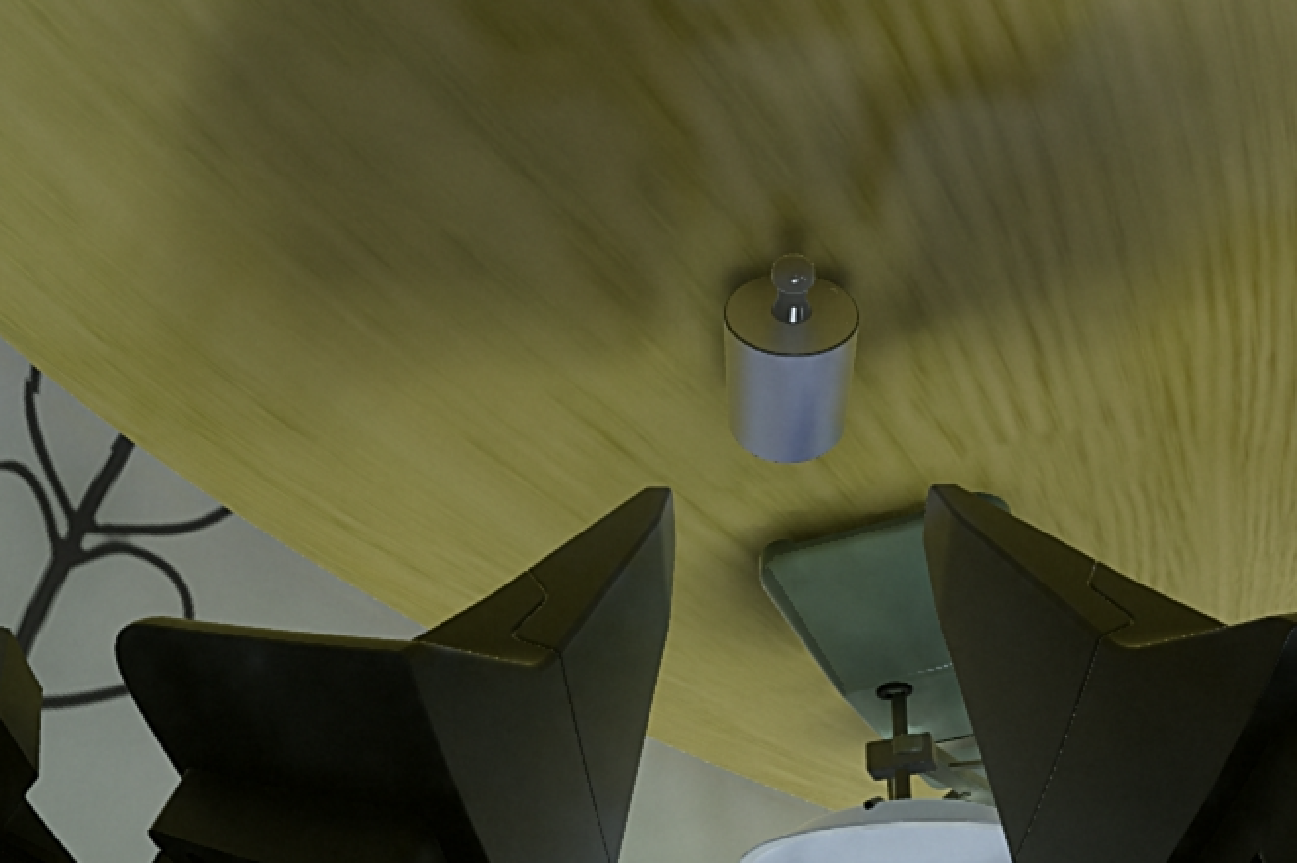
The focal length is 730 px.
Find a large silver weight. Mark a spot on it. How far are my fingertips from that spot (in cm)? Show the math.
Where the fingertips would meet: at (800, 518), depth ~ 11.3 cm
Large silver weight: at (785, 357), depth ~ 11.5 cm
Ahead = object depth - fingertip depth = 11.5 - 11.3 = 0.2 cm
Right of the fingertips ~ -0.2 cm
Down from the fingertips ~ -2.5 cm
Straight-line distance = sqrt(ahead**2 + right**2 + down**2) = sqrt(0.2**2 + (-0.2)**2 + (-2.5)**2) = 2.5 cm
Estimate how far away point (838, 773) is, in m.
0.382
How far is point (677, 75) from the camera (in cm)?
10.0
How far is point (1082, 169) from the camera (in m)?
0.110
